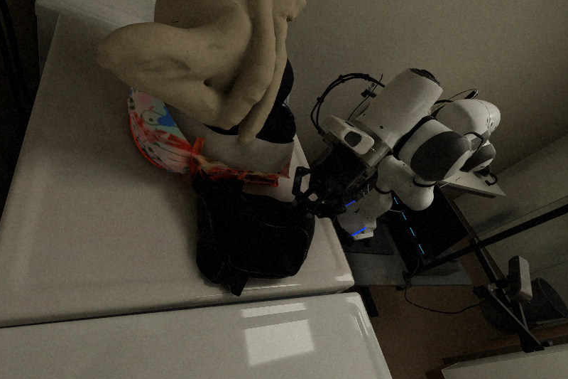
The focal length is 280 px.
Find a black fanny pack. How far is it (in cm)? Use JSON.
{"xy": [247, 247], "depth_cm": 46.3}
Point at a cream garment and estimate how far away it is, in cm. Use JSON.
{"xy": [211, 23], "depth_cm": 38.4}
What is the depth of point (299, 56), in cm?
182.7
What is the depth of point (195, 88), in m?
0.410
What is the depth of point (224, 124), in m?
0.461
